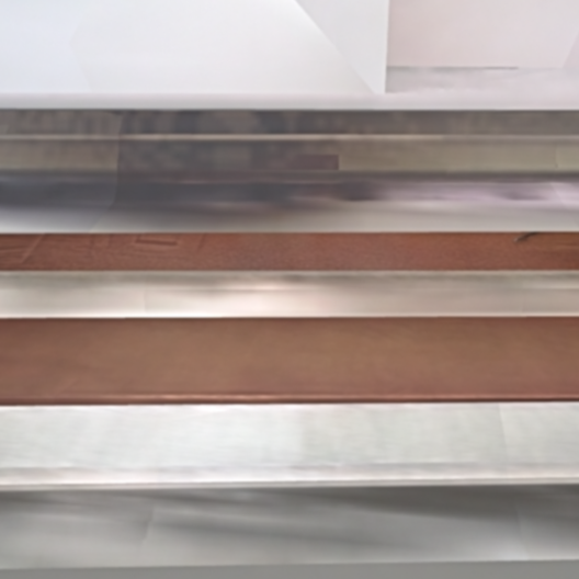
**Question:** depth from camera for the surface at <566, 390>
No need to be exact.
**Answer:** About 34 inches

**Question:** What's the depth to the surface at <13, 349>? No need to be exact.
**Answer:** About 36 inches

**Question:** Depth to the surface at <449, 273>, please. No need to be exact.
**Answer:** About 29 inches

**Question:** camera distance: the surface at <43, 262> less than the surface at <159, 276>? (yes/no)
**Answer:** No

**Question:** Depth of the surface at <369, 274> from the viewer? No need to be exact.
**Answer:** About 29 inches

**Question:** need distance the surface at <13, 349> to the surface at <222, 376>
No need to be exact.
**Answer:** About 8 inches

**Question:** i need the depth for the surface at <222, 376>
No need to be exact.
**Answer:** About 35 inches

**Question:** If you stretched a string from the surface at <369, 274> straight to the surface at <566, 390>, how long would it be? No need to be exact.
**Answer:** About 10 inches

